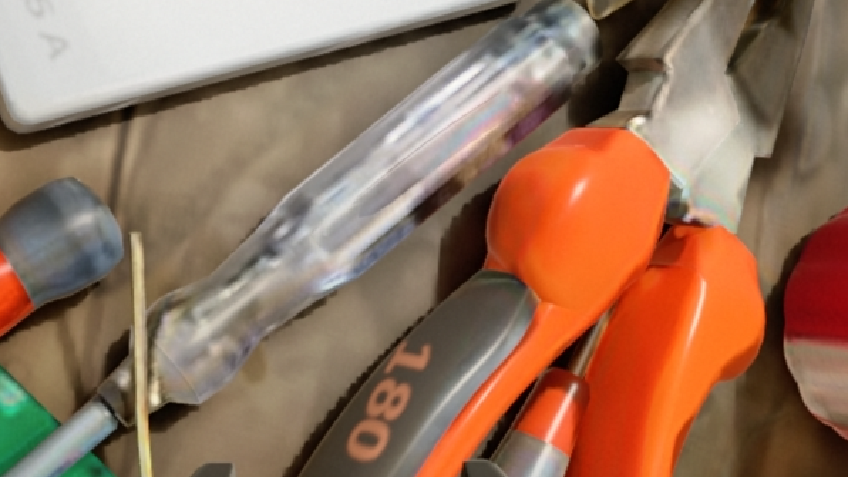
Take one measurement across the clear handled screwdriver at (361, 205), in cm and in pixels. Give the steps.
Real size: about 1.6 cm
Opposite edges: (326, 162), (394, 246)
Apparent size = sqrt((394 - 326)^2 + (246 - 162)^2) = 108 px
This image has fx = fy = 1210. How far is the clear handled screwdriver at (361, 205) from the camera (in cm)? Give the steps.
Depth = focal length * real size / apparent size = 1210 * 1.6 / 108 = 17.9 cm
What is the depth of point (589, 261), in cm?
18.0
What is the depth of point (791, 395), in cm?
22.6
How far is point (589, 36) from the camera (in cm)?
19.0
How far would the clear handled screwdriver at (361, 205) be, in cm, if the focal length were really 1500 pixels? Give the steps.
Depth = focal length * real size / apparent size = 1500 * 1.6 / 108 = 22.2 cm
